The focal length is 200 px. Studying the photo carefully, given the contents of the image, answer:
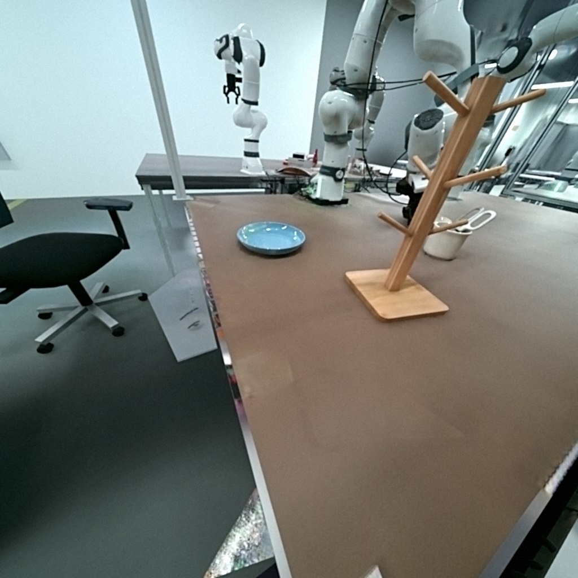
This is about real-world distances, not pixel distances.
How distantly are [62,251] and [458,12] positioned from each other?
1.701 m

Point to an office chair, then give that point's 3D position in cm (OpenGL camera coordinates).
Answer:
(42,271), at (-105.8, 7.4, -87.6)

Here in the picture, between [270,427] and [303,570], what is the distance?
0.100 meters

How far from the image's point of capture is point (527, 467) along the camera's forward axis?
0.219 metres

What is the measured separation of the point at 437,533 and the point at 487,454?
0.107 metres

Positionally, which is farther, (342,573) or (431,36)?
(431,36)

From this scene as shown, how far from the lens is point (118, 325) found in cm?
118.3

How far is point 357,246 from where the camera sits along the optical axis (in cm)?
64.8

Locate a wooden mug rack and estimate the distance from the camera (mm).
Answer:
[394, 301], 413 mm

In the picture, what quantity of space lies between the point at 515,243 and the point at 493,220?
35.8 centimetres

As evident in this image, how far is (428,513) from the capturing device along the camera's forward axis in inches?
7.29

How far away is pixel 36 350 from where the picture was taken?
1.051 m

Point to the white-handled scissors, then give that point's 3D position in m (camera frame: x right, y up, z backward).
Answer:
(482, 213), at (0.545, 0.213, -0.575)

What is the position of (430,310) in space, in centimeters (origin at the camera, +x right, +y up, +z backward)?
(27.7, -4.2, -39.8)

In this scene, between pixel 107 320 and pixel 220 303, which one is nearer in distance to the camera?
pixel 220 303

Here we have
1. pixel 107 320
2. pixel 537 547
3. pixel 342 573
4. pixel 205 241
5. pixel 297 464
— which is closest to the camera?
pixel 342 573

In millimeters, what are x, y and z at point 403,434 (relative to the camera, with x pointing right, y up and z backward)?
(131, -167, -234)

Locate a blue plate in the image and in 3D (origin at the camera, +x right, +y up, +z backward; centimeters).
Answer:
(262, 243), at (-7.6, 13.2, -59.3)

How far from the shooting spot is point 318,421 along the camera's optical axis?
0.781 feet

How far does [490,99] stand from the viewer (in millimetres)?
260

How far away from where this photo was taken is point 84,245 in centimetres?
106.6
